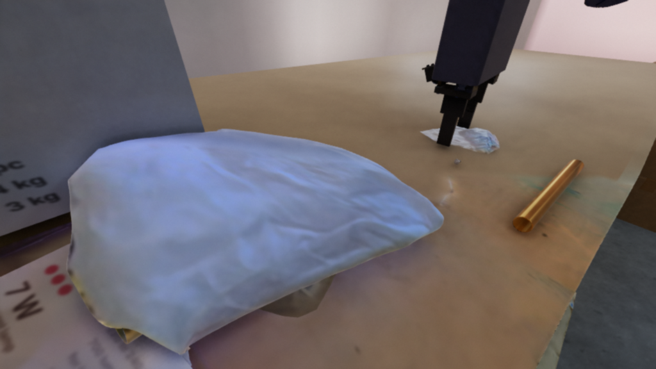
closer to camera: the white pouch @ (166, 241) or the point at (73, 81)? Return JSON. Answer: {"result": "white pouch @ (166, 241)"}
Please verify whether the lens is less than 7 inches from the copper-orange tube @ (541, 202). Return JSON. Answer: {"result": false}
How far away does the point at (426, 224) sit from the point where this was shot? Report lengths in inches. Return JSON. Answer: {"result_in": 6.6}
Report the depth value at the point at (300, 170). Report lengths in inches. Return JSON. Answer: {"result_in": 6.9}
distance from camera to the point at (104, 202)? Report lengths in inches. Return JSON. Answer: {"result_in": 4.2}
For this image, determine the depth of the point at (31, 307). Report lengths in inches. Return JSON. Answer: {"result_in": 4.1}
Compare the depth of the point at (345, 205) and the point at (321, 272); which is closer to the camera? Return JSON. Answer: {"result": "point at (321, 272)"}
